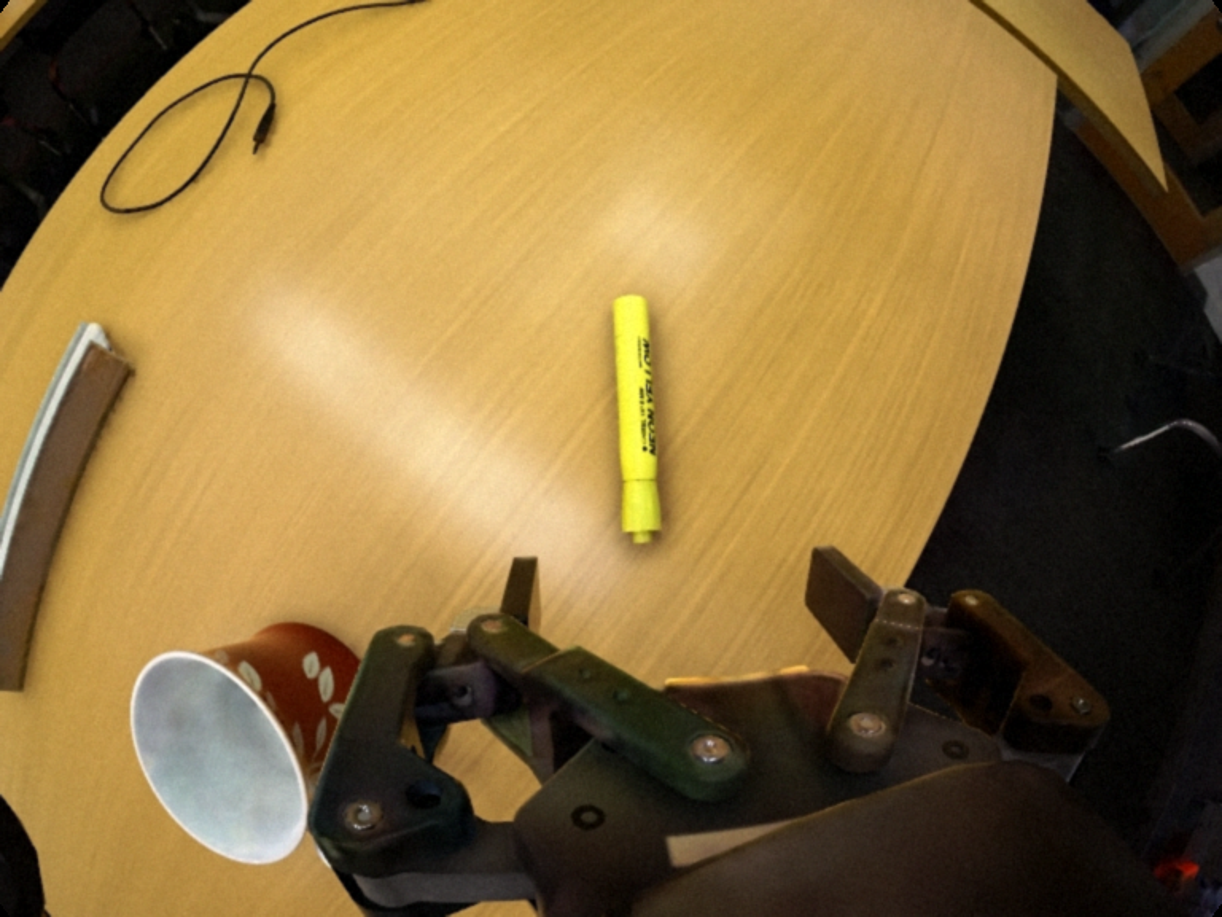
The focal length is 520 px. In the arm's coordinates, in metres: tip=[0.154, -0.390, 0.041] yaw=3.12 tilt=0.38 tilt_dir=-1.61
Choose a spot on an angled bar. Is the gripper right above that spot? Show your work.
Angled bar: at (46, 503)
Where the gripper would land: (640, 554)
Gap right in the picture ≈ -0.394 m
Gap up in the picture ≈ 0.015 m
Picture right, in the arm's axes = (cos(yaw), sin(yaw)) = (cos(3.12), sin(3.12)) = (-1.000, 0.022)
Picture up, in the arm's axes = (-sin(yaw), cos(yaw)) = (-0.022, -1.000)
Move = gap right × picture right + gap up × picture up = -0.394 × (-1.000, 0.022) + 0.015 × (-0.022, -1.000) = (0.394, -0.024) m
Target = tip + move = (0.154, -0.390) + (0.394, -0.024) = (0.548, -0.414) m
Length of the move = √(0.394² + (-0.024)²) = 0.395 m
Lined up (within 0.02 m)? 0.395 ≥ 0.02, so no
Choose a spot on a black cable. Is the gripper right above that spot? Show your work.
Black cable: at (260, 129)
Where the gripper would land: (640, 554)
Gap right in the picture ≈ -0.259 m
Gap up in the picture ≈ 0.283 m
Picture right, in the arm's axes = (cos(yaw), sin(yaw)) = (cos(3.12), sin(3.12)) = (-1.000, 0.022)
Picture up, in the arm's axes = (-sin(yaw), cos(yaw)) = (-0.022, -1.000)
Move = gap right × picture right + gap up × picture up = -0.259 × (-1.000, 0.022) + 0.283 × (-0.022, -1.000) = (0.253, -0.289) m
Target = tip + move = (0.154, -0.390) + (0.253, -0.289) = (0.407, -0.679) m
Length of the move = √(0.253² + (-0.289)²) = 0.384 m
Lined up (within 0.02 m)? 0.384 ≥ 0.02, so no
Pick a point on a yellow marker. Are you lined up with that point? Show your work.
Yellow marker: at (640, 448)
Where the gripper would land: (640, 554)
Gap right in the picture ≈ -0.001 m
Gap up in the picture ≈ 0.049 m
Picture right, in the arm's axes = (cos(yaw), sin(yaw)) = (cos(3.12), sin(3.12)) = (-1.000, 0.022)
Picture up, in the arm's axes = (-sin(yaw), cos(yaw)) = (-0.022, -1.000)
Move = gap right × picture right + gap up × picture up = -0.001 × (-1.000, 0.022) + 0.049 × (-0.022, -1.000) = (0.000, -0.049) m
Target = tip + move = (0.154, -0.390) + (0.000, -0.049) = (0.154, -0.439) m
Length of the move = √(0.000² + (-0.049)²) = 0.049 m
Lined up (within 0.02 m)? 0.049 ≥ 0.02, so no
